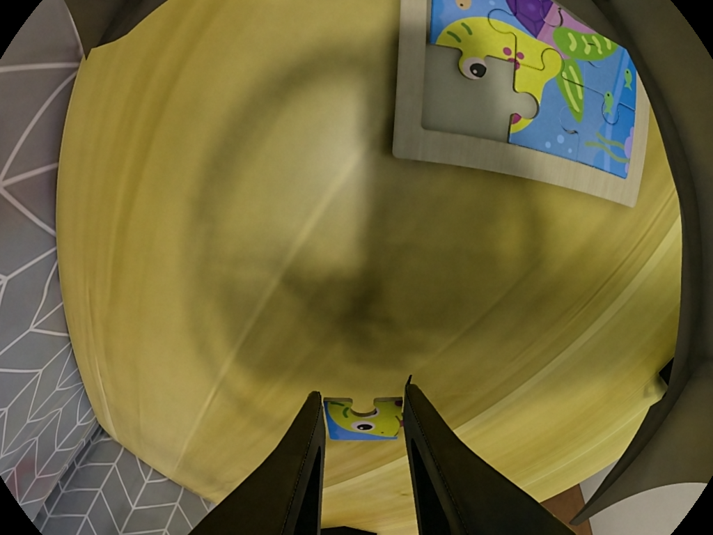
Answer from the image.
the sea turtle puzzle board located at (x=436, y=116) z distance from camera = 8 centimetres
the spot at pixel (x=593, y=137) camera depth = 7 centimetres
viewer distance to the spot at pixel (x=173, y=268) = 13 centimetres
the spot at pixel (x=157, y=468) distance from viewpoint = 36 centimetres
the spot at pixel (x=214, y=184) camera distance = 10 centimetres
further back: the spot at pixel (x=429, y=141) or the spot at pixel (x=617, y=405) = The spot at pixel (x=617, y=405)
